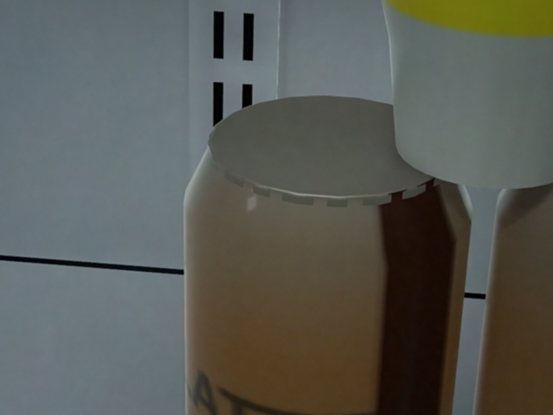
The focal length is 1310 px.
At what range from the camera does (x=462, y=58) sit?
25.5 cm

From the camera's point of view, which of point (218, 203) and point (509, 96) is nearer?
point (509, 96)

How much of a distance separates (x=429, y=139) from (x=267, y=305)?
48 millimetres

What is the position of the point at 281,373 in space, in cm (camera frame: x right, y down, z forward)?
(0.1, 3.5, 28.0)

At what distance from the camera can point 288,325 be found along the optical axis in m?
0.274

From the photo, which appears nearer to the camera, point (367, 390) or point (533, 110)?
point (533, 110)

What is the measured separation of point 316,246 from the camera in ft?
0.876

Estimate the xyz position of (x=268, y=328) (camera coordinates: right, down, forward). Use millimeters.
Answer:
(-2, 25, 277)

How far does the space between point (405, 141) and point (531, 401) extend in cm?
6.4

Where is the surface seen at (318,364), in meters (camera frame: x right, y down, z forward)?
(0.009, 0.033, 0.277)

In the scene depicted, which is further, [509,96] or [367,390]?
[367,390]

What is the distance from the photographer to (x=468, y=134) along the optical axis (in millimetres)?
264

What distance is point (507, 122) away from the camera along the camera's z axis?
0.261m

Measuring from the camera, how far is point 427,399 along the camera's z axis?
0.962 ft

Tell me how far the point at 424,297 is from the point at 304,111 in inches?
2.15

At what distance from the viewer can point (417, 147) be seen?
0.899ft

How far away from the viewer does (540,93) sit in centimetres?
25.8

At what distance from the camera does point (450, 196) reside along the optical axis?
28.0cm

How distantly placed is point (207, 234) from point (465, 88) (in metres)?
0.063

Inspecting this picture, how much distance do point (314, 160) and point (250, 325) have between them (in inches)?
1.48
